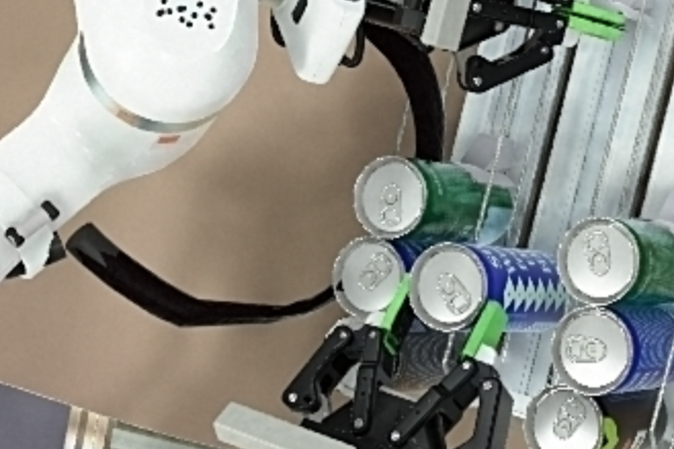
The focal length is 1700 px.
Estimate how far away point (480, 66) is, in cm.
105.7
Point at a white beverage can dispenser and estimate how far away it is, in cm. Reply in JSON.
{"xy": [595, 128], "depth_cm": 115.2}
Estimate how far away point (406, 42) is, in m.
1.11
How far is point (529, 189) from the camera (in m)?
1.17
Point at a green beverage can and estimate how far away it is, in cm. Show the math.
Position in the image: (584, 261)
Opposite edges: (626, 219), (626, 305)
Size in the image = 305 - 219 = 86 px
Actual size ~ 5.1 cm
Depth = focal length * actual size / size in the image = 1700 * 5.1 / 86 = 100.8 cm
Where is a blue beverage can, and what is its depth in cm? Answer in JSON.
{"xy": [623, 349], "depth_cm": 99.0}
